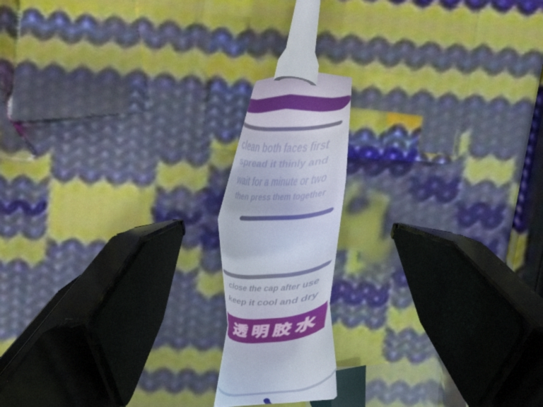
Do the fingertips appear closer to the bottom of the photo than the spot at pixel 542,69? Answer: yes
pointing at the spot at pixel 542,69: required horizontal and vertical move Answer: 9.8 cm to the right, 4.7 cm up
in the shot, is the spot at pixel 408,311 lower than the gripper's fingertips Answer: yes
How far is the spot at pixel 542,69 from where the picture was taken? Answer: about 11.4 cm
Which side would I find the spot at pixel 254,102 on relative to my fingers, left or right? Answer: left
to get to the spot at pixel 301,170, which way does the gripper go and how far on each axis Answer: 0.4 cm to the right, 1.8 cm up, 0.7 cm forward
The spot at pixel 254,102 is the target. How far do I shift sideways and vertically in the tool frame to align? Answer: 1.1 cm to the left, 3.9 cm up
